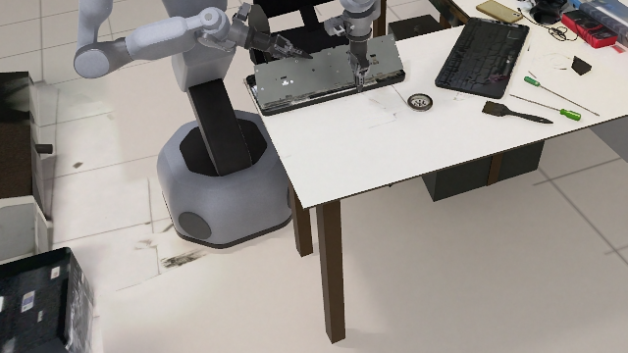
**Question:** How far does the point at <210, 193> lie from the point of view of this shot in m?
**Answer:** 2.14 metres

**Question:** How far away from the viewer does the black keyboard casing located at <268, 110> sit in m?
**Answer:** 1.71 metres

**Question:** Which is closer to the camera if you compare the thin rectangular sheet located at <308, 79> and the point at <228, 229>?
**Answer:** the thin rectangular sheet located at <308, 79>

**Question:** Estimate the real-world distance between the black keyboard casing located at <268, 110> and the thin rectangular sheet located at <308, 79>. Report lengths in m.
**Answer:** 0.15 metres

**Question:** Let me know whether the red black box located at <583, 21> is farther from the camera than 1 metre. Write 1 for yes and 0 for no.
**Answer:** 1

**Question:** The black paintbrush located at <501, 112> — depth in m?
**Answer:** 1.65 metres

